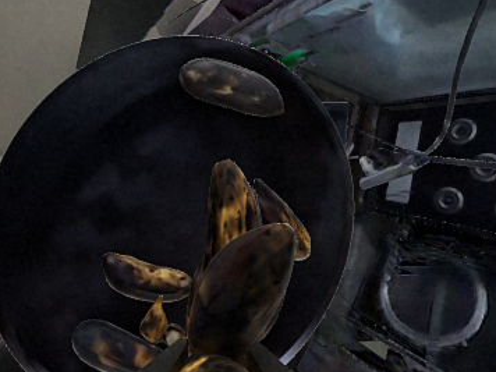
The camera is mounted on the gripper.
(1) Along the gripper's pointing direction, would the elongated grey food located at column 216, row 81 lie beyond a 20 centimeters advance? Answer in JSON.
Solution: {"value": false}
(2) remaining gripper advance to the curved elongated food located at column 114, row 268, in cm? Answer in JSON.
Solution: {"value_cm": 7.6}
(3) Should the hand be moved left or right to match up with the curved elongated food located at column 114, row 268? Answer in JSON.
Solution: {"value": "left"}
